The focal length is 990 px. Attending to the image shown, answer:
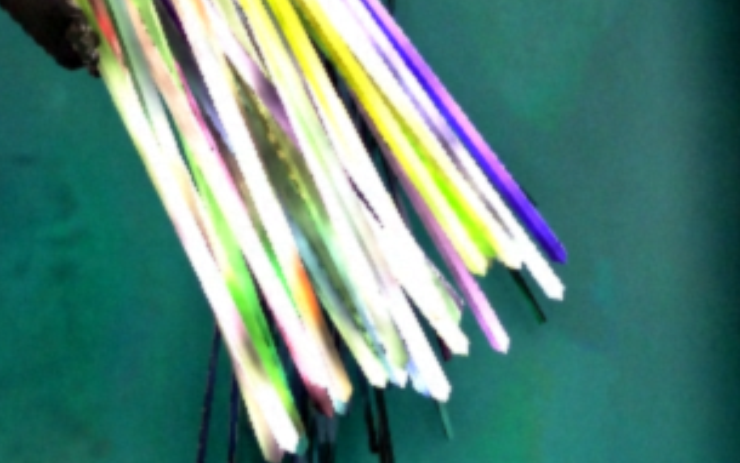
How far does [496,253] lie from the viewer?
120 mm

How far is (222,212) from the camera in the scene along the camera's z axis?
120 millimetres

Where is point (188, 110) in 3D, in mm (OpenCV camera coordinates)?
(-22, -14, 121)

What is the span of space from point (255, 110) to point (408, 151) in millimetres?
22

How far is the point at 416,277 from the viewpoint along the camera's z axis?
113 millimetres

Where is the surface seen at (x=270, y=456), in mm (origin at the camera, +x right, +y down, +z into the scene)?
(-11, 25, 110)

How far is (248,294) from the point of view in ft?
0.389

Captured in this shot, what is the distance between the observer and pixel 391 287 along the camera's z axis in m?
0.112

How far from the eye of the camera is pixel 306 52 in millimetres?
117

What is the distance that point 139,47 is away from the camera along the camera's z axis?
0.383 ft

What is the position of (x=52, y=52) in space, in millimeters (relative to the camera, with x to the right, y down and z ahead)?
(-35, -20, 113)

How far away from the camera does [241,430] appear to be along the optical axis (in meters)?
0.175

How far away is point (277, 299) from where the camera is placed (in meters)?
0.117
